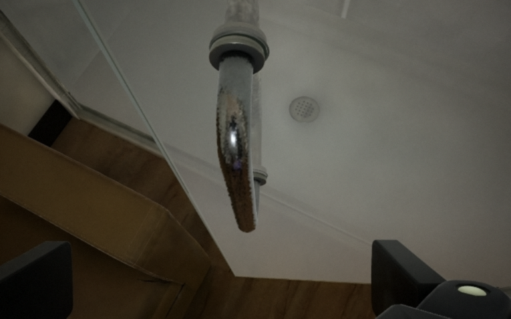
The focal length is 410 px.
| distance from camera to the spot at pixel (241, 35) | 21.7cm. |
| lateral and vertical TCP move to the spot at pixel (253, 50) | Right: 0.8cm, then up: 8.5cm. |
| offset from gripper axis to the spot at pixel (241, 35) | Right: 0.2cm, then up: 9.2cm. |
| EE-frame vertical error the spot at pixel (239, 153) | Up: 3.0cm. |
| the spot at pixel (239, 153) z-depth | 21.7cm. |
